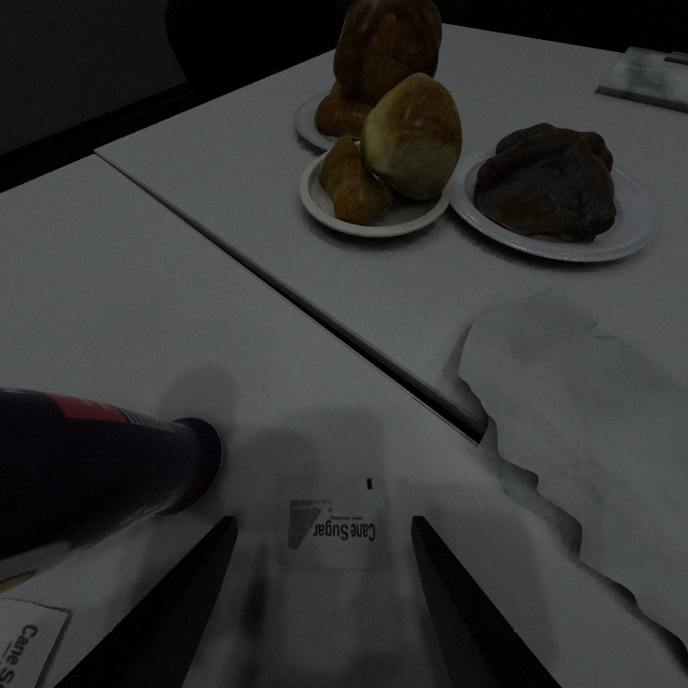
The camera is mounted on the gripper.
[INFO] straight-line distance the white sachet @ 339,537 to the white napkin @ 586,411: 15.8 cm.
[INFO] the dark brown bread @ 567,200 camera distance: 17.6 cm.
[INFO] camera range to the white napkin @ 586,411: 12.5 cm.
